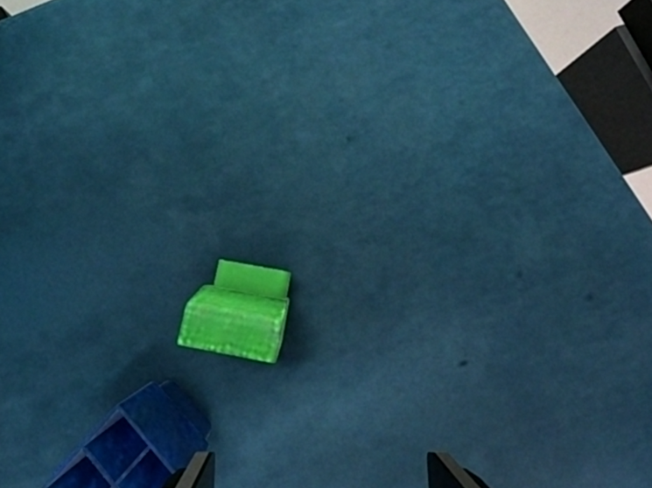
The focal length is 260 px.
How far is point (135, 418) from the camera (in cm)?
15.8
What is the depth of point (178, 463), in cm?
15.7
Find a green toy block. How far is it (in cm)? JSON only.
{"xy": [236, 313], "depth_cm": 16.5}
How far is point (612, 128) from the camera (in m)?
0.284
